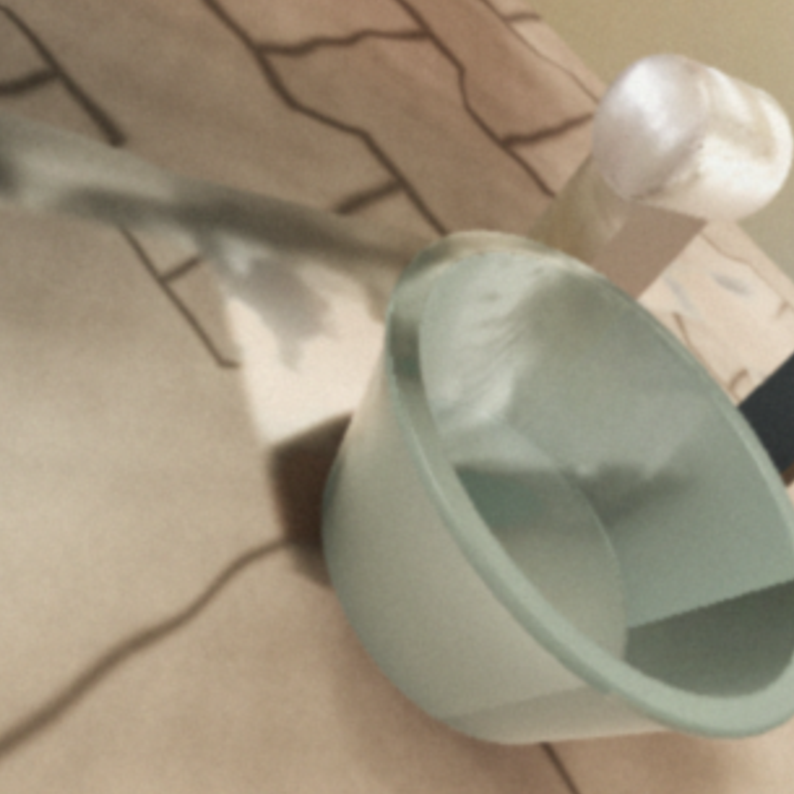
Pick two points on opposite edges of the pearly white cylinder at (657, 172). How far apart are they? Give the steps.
True size ≈ 8.7 cm
Edges: (591, 135), (739, 218)
Apparent size = √((739 - 591)² + (218 - 135)²) = 170 px
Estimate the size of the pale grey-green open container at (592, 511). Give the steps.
True size ≈ 19.5 cm
Edges: (569, 255), (575, 739)
Apparent size = √((575 - 569)² + (739 - 255)²) = 484 px
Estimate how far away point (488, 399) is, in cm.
46.7
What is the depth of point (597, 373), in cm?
46.7
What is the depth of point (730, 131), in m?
0.472
